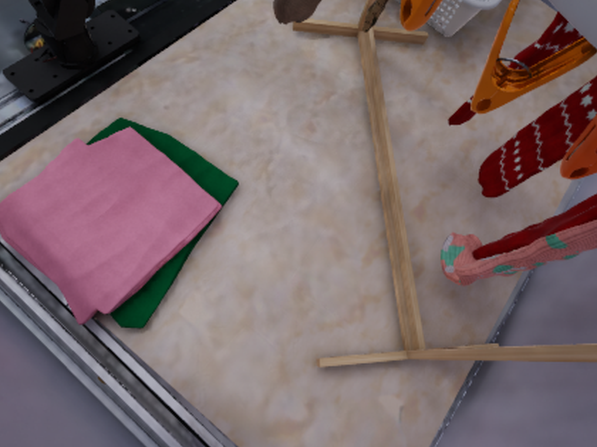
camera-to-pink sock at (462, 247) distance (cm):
51.0
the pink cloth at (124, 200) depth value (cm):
50.9
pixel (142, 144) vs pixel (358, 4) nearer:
pixel (142, 144)
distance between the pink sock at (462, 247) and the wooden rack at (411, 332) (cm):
13.9
